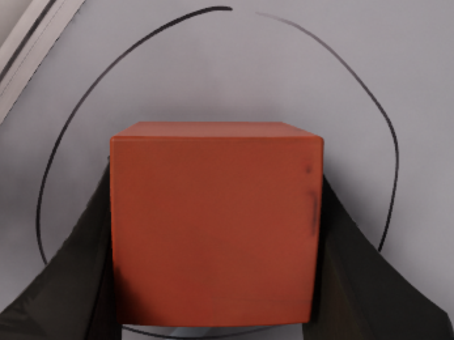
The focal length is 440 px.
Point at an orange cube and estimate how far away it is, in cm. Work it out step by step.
Pixel: (190, 194)
Edge pixels: (111, 224), (320, 224)
Size in the image = 320 - 111 = 209 px
Real size ≈ 5.0 cm
Distance from the camera = focal length × real size / size in the image = 440 × 5.0 / 209 = 10.5 cm
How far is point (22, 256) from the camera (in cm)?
15.2
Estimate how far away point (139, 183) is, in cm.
9.9
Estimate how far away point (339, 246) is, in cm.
10.0
